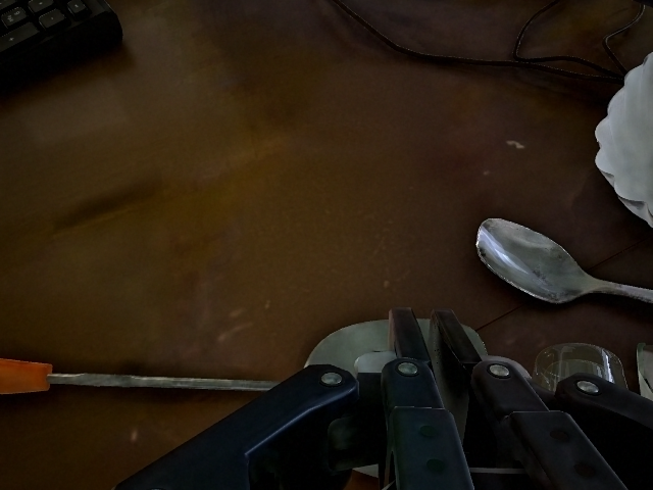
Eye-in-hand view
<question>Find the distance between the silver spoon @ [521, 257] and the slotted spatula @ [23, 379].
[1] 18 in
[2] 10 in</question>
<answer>2</answer>
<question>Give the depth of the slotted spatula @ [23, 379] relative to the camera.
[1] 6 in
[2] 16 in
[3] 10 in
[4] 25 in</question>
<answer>3</answer>
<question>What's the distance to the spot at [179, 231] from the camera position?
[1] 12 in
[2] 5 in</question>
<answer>1</answer>
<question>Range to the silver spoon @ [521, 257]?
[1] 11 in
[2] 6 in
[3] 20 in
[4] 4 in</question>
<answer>1</answer>
